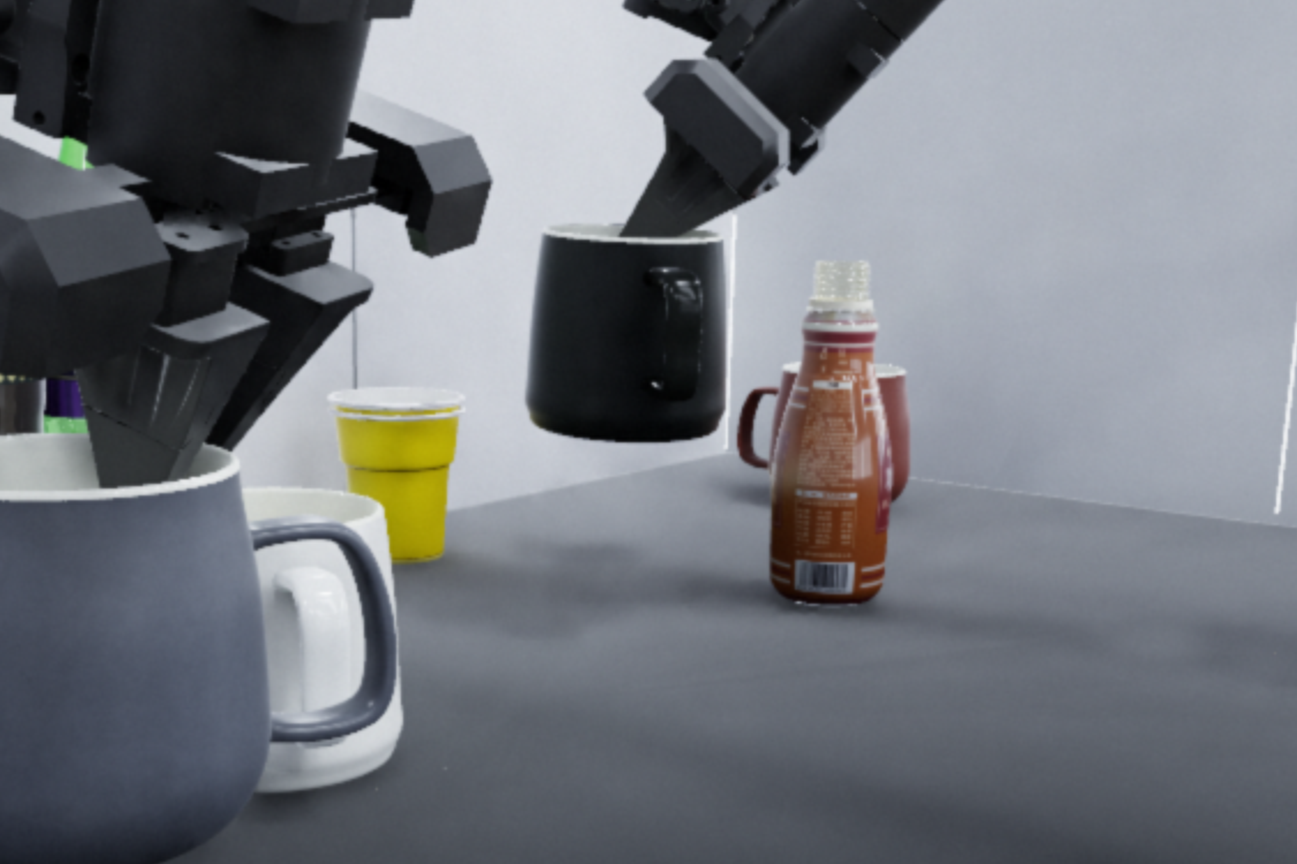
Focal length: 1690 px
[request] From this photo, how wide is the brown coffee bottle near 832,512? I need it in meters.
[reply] 0.053
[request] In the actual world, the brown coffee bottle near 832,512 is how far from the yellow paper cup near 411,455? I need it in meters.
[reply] 0.228
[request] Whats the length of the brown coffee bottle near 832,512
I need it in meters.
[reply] 0.165
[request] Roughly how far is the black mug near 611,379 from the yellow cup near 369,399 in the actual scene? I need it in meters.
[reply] 0.240
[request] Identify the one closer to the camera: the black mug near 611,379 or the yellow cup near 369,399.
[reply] black mug
